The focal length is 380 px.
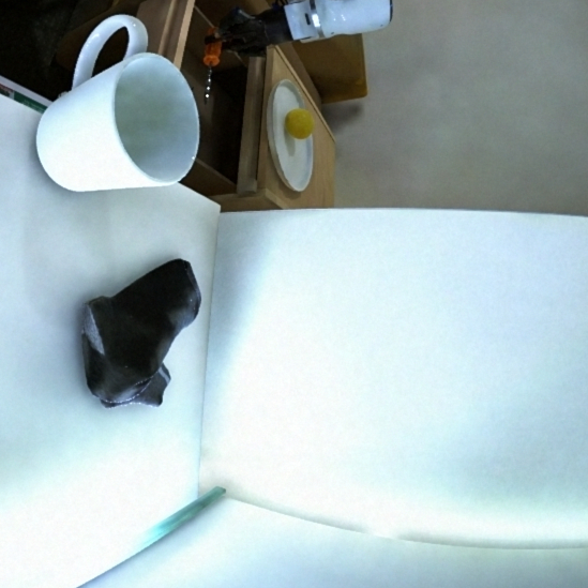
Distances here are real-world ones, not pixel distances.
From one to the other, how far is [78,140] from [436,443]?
1.411 ft

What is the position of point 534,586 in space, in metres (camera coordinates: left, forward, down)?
(-0.239, 0.231, 0.273)

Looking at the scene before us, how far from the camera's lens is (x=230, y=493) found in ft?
1.475

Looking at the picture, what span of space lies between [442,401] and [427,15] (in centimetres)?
174.1

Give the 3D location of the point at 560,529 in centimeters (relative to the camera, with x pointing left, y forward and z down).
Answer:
(-32.4, 30.8, 27.5)

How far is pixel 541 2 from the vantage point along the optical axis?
113.6cm

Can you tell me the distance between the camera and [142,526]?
1.160ft

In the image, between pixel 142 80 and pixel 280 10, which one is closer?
pixel 142 80

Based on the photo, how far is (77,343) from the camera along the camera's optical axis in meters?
0.277

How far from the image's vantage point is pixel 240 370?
0.459 metres

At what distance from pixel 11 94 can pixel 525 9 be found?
1.986m

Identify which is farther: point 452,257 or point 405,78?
point 405,78

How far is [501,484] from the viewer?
343 mm

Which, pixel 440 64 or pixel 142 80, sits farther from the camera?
pixel 440 64

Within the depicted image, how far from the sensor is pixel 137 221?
1.115ft

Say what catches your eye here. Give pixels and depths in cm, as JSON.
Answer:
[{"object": "yellow lemon", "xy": [298, 124], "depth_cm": 76.0}, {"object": "white plate", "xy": [290, 155], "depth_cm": 82.5}, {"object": "white mug", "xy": [123, 125], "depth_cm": 27.0}]

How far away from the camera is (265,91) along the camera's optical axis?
2.411 feet

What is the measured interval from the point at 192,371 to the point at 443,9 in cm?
184.7
